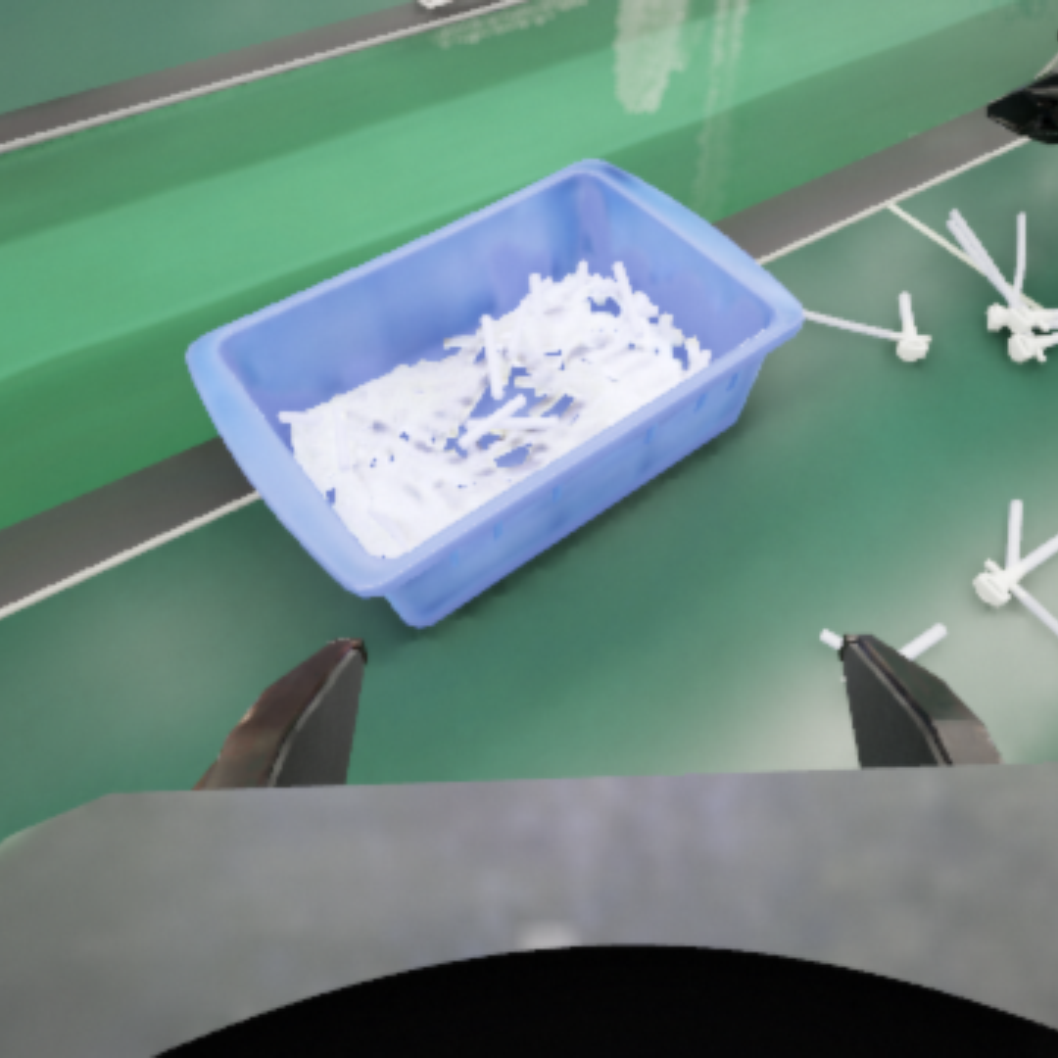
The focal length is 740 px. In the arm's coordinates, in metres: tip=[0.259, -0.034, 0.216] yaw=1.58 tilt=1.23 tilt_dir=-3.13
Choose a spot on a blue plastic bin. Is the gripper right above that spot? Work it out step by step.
Blue plastic bin: pixel (592, 213)
Where the gripper would land: (607, 810)
Error right in the picture ≈ -0.008 m
Error up in the picture ≈ 0.262 m
Picture right, in the arm's axes = (cos(yaw), sin(yaw)) = (cos(1.58), sin(1.58)) = (-0.009, 1.000)
Picture up, in the arm's axes = (-sin(yaw), cos(yaw)) = (-1.000, -0.009)
Move = error right × picture right + error up × picture up = -0.008 × (-0.009, 1.000) + 0.262 × (-1.000, -0.009) = (-0.262, -0.010) m
Goal = tip + move = (0.259, -0.034) + (-0.262, -0.010) = (-0.003, -0.044) m
Length of the move = √((-0.262)² + (-0.010)²) = 0.262 m
Lined up (within 0.02 m)? 0.262 ≥ 0.02, so no
